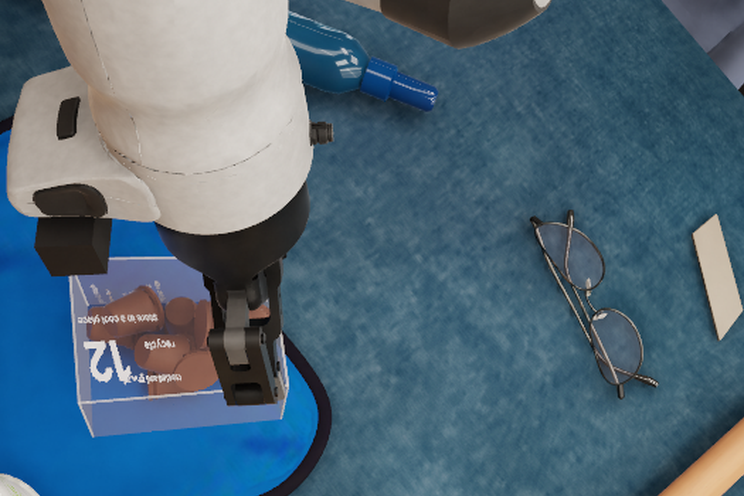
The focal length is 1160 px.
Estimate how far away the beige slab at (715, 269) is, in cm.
84.9
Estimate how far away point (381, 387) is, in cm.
75.4
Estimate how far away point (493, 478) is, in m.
0.748
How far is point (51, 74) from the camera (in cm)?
51.6
